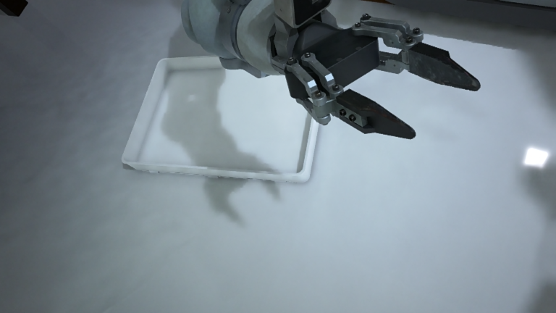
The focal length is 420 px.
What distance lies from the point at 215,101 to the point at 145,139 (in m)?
0.179

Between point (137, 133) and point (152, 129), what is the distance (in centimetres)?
3.7

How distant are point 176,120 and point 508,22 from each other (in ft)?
2.165

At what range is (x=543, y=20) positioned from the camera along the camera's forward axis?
654 millimetres

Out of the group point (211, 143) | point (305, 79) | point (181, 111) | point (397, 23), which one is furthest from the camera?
point (181, 111)

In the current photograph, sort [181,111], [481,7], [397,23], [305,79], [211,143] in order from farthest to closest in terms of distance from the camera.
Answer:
1. [181,111]
2. [211,143]
3. [481,7]
4. [397,23]
5. [305,79]

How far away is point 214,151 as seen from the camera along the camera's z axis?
858mm

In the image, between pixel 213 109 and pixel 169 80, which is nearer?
pixel 213 109

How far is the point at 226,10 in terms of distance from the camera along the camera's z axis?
0.418m

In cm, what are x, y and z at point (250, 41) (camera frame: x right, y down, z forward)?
(-2.5, -10.4, 38.5)

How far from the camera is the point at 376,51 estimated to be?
1.110ft

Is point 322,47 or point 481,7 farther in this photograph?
point 481,7

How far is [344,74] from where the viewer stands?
330 millimetres

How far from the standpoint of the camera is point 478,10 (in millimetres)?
698

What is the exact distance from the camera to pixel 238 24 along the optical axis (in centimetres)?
39.7

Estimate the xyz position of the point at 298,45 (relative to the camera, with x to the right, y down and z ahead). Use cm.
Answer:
(1.7, -9.1, 34.9)

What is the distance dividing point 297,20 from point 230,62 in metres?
0.185

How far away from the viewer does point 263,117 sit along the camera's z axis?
0.854 m

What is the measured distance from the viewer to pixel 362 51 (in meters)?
0.329

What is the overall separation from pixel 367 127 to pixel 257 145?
556 mm

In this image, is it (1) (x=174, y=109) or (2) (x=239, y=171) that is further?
(1) (x=174, y=109)

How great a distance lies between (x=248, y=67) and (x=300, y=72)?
0.178 m

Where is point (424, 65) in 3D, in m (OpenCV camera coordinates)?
(0.107, -0.066, 0.308)
